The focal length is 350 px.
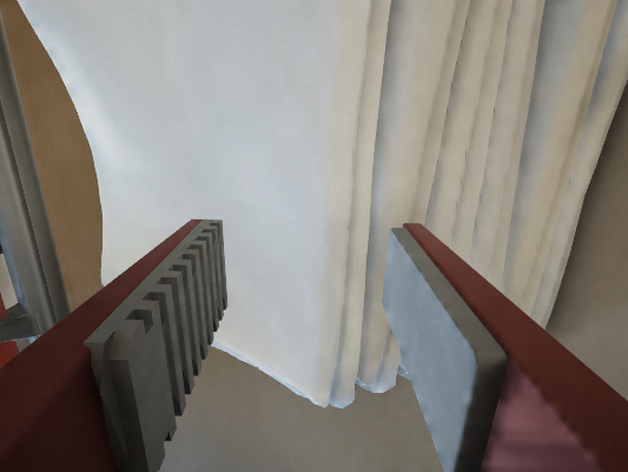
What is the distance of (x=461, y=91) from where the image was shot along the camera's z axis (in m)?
0.10

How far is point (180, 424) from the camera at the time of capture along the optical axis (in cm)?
44.8

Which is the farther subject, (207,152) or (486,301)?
(207,152)

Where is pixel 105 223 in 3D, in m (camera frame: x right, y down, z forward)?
(-0.116, -0.007, 0.191)

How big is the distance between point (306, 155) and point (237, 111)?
30mm

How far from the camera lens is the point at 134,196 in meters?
0.17

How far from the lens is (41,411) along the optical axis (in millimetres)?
27

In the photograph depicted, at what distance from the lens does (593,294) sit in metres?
0.14

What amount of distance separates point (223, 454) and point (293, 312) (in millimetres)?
360

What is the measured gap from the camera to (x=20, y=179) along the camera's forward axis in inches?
21.75

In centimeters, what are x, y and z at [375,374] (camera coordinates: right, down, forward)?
(2.3, 5.2, 13.2)

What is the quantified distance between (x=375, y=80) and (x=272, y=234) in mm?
57

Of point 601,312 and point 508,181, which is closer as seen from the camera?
point 508,181

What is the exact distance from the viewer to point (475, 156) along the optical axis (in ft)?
0.35

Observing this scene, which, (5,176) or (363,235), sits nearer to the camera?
(363,235)

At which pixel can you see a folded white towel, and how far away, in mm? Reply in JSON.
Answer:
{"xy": [577, 34], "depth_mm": 101}

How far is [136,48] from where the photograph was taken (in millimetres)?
127

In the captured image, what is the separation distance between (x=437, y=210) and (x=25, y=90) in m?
0.61
